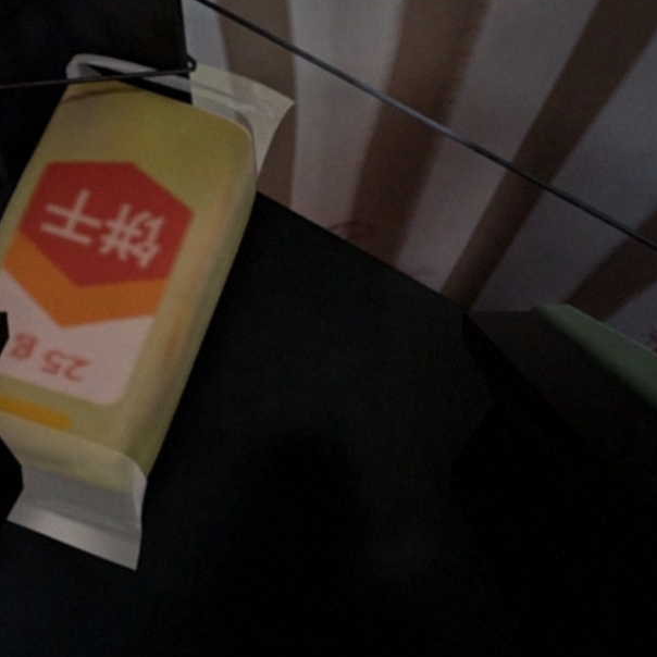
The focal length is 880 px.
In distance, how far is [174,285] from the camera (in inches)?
5.72

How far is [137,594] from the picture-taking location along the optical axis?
0.150m

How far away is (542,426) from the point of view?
72 mm

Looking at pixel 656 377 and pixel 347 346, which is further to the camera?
pixel 347 346

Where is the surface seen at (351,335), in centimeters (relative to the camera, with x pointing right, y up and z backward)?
(0.4, -0.1, -17.1)

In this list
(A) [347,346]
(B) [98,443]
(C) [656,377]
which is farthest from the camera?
(A) [347,346]

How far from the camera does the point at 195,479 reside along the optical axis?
0.158 metres

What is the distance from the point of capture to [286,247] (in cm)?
17.6

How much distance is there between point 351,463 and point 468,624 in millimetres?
35

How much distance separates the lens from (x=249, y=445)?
0.161 metres

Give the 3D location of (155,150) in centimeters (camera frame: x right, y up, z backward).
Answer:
(-3.0, 3.1, -15.4)

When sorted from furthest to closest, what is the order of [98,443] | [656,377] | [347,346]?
[347,346] → [98,443] → [656,377]

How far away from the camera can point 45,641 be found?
0.478 ft

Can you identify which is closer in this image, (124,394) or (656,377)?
(656,377)

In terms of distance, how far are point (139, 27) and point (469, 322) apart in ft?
0.293

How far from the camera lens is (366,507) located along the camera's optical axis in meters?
0.159

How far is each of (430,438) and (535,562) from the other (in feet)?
0.286

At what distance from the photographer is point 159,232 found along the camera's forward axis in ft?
0.485

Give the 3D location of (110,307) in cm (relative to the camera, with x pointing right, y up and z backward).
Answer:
(-3.6, 0.3, -14.3)

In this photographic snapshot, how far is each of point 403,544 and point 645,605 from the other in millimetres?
97

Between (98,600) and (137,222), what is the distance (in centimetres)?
6.5

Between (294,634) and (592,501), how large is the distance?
99 mm
